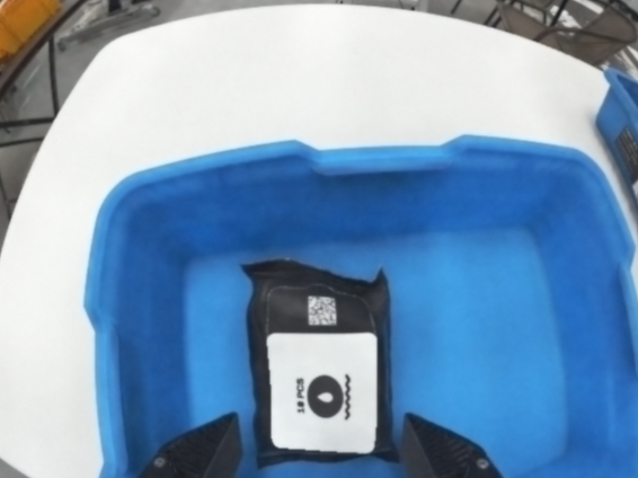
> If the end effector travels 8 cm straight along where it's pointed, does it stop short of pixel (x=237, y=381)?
no
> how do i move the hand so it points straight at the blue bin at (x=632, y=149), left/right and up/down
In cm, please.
right: 33.9 cm / up: 21.1 cm
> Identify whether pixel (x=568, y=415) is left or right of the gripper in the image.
right
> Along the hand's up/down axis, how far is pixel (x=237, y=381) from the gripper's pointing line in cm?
up: 0.7 cm
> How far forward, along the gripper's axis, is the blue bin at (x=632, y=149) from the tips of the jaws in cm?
7.7 cm
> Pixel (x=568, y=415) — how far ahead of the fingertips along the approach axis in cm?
1.7 cm
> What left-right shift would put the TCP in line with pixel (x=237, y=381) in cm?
left: 5.4 cm
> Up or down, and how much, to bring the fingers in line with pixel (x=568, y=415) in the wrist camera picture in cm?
down: 2.9 cm
